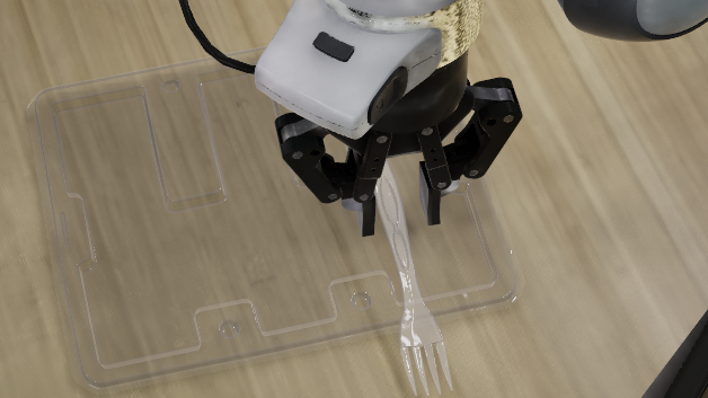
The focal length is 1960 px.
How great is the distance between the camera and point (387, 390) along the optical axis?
111.7 centimetres

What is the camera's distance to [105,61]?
126.7 centimetres

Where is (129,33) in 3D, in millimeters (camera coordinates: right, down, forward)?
(-147, -108, 1281)

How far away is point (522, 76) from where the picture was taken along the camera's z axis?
1253mm

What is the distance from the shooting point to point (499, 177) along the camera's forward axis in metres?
1.21

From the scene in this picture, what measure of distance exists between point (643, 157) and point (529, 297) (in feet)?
0.42

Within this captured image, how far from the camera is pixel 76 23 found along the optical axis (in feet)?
4.22

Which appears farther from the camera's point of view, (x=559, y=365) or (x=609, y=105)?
(x=609, y=105)

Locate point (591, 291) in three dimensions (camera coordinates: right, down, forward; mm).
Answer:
(140, 55, 1154)

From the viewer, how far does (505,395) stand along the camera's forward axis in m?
1.11

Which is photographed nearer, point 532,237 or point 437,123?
point 437,123

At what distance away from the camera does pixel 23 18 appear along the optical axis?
4.232ft

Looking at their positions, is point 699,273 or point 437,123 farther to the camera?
point 699,273

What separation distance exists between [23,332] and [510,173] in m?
0.31

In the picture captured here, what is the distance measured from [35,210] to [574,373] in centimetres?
34.3

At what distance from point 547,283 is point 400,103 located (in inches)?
7.56

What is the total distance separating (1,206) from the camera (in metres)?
1.20
